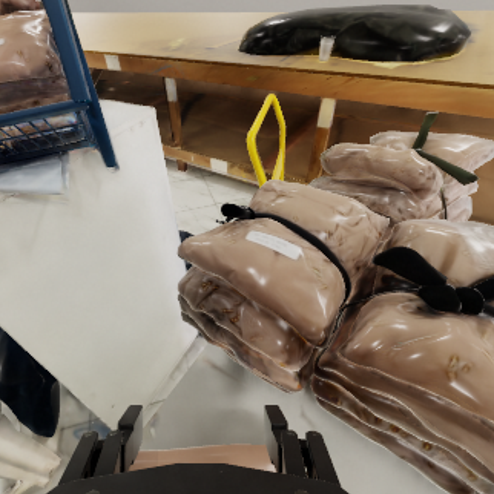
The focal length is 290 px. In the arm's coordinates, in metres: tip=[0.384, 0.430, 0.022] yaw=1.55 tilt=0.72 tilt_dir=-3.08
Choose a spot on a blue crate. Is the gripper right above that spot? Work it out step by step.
Blue crate: pixel (71, 45)
Spot straight below the gripper: (212, 453)
Offset right in the image ≈ -0.161 m
Offset up in the image ≈ 0.396 m
Image right, in the arm's axes = (cos(yaw), sin(yaw)) = (cos(1.55), sin(1.55)) = (0.021, 1.000)
Image up, in the arm's axes = (-sin(yaw), cos(yaw)) = (-1.000, 0.021)
Move = offset right × image right + offset up × image up = -0.161 × (0.021, 1.000) + 0.396 × (-1.000, 0.021) = (-0.399, -0.153) m
Goal = tip + move = (0.384, 0.430) + (-0.399, -0.153) = (-0.015, 0.277) m
Distance to move = √((-0.399)² + (-0.153)²) = 0.427 m
Lined up (within 0.02 m)? 0.427 ≥ 0.02, so no
